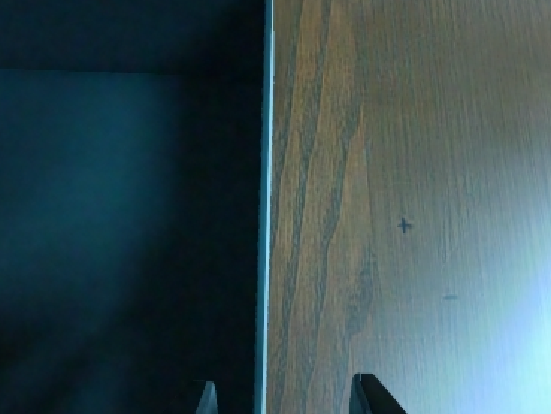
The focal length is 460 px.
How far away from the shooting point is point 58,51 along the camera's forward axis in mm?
209

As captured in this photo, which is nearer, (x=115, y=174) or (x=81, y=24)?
(x=81, y=24)

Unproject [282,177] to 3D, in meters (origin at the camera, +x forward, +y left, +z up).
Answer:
(0.220, -0.004, 0.014)

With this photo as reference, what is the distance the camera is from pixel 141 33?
0.192 meters

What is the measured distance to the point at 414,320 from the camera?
20.7 centimetres

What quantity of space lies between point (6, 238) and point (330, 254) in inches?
5.67

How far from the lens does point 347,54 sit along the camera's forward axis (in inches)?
9.15

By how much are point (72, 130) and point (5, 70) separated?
45 mm

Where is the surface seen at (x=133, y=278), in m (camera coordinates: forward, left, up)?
(0.208, 0.062, -0.031)

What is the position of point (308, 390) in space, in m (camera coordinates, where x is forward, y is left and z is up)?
(0.201, -0.014, -0.079)

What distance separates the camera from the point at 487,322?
20.6 cm

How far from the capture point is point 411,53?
0.763 ft

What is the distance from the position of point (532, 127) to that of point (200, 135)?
6.45 inches

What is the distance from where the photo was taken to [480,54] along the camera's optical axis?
0.764ft

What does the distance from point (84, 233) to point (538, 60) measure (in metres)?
0.239

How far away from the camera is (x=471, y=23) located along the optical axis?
0.775 feet

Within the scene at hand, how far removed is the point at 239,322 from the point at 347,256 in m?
0.056

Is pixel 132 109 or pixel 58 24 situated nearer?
pixel 58 24

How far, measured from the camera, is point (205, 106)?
0.734 feet

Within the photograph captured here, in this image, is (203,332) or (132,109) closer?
(203,332)

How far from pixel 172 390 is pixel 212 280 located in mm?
48
